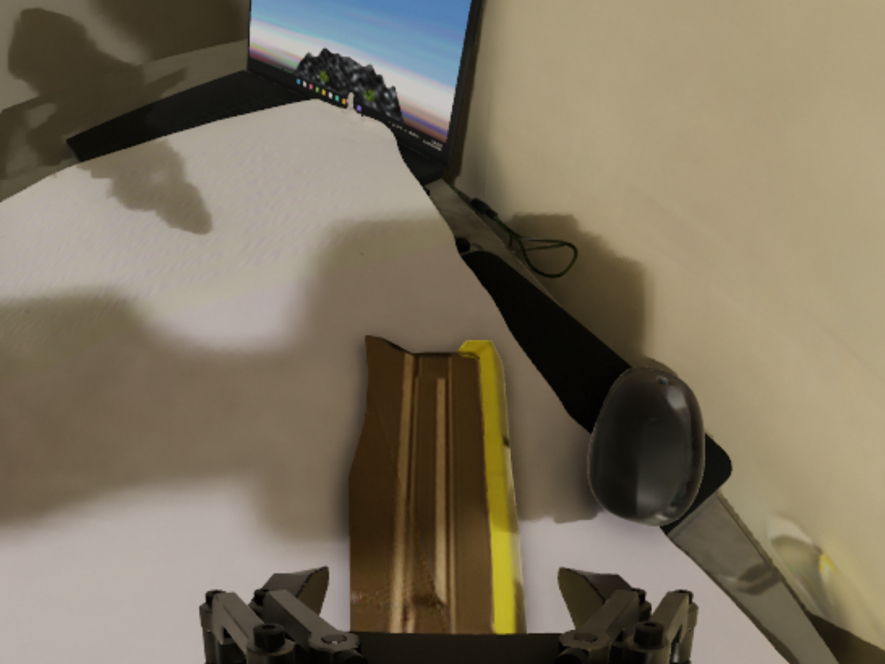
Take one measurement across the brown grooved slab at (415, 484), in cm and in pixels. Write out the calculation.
Physical size: about 7.7 cm
Opposite edges: (348, 486), (513, 483)
Apparent size = sqrt((513 - 348)^2 + (486 - 483)^2) = 165 px
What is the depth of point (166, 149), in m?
0.495
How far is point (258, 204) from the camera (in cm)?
42.6
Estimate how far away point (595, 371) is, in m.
0.340
